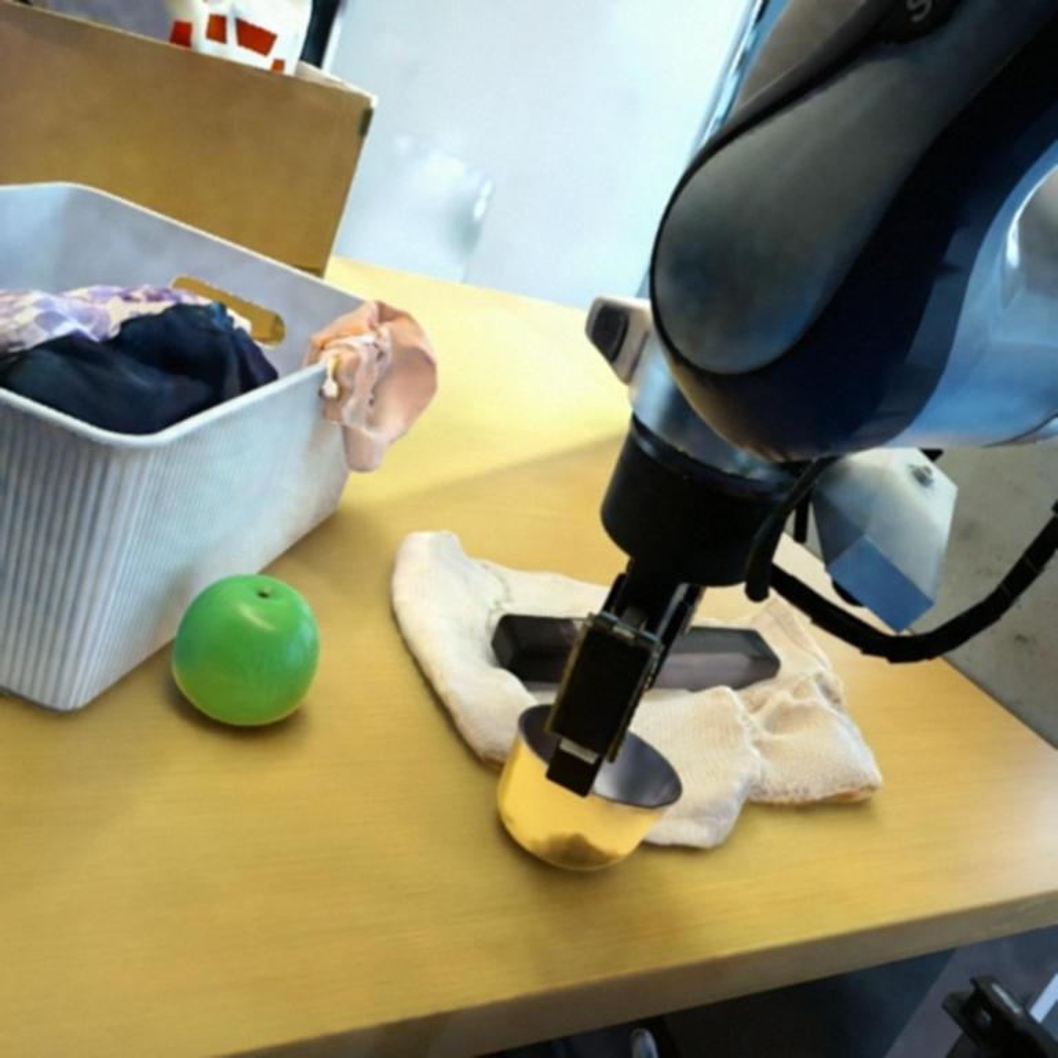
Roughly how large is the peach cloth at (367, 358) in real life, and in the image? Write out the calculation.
Actual size ≈ 8.9 cm
Edge pixels: (346, 314), (404, 434)
Size in the image = √((404 - 346)² + (434 - 314)²) = 133 px
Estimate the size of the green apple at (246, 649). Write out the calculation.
Actual size ≈ 8.0 cm
Edge pixels: (232, 723), (262, 575)
Size in the image = √((262 - 232)² + (723 - 575)²) = 151 px
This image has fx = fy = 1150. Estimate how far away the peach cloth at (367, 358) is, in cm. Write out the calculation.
Depth = focal length · actual size / size in the image = 1150 · 8.9 / 133 = 77.0 cm
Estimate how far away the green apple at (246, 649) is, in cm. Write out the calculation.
Depth = focal length · actual size / size in the image = 1150 · 8.0 / 151 = 60.9 cm
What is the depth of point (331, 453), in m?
0.806
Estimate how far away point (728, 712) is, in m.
0.747
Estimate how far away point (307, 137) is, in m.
1.099
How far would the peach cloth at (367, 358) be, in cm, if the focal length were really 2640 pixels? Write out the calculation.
Depth = focal length · actual size / size in the image = 2640 · 8.9 / 133 = 176.7 cm
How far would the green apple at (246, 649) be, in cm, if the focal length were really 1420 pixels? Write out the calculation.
Depth = focal length · actual size / size in the image = 1420 · 8.0 / 151 = 75.2 cm
